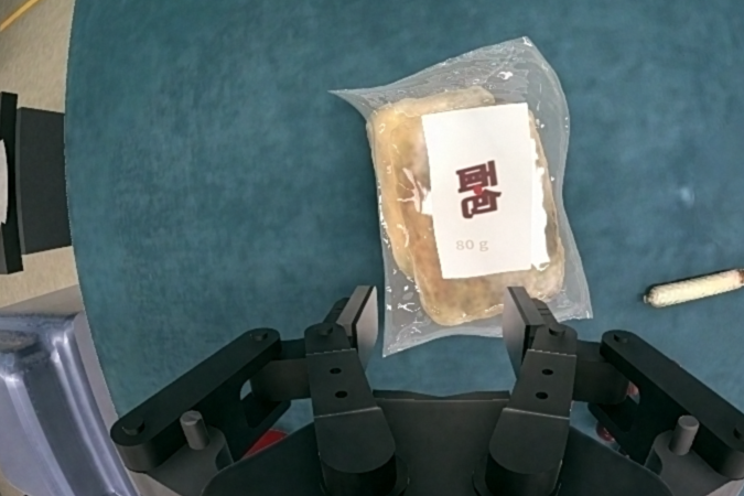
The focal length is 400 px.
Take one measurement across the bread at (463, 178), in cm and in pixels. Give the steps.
Real size ≈ 13.3 cm
Edge pixels: (440, 63), (497, 337)
Size in pixels = √((497 − 440)² + (337 − 63)²) = 280 px
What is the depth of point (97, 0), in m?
0.216
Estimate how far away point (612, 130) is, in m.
0.204
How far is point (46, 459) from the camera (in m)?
0.254
